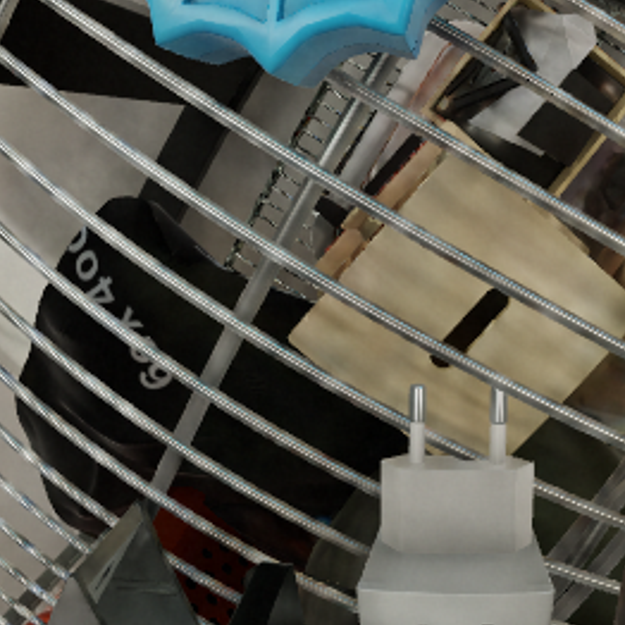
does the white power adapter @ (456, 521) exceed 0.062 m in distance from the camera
yes

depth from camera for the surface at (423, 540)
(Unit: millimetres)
approx. 130 mm

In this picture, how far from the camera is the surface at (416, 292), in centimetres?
approx. 33.1 cm

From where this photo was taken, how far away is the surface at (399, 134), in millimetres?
approx. 515 mm

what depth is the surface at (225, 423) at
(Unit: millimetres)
approx. 519 mm

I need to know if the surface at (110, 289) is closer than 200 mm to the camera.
no

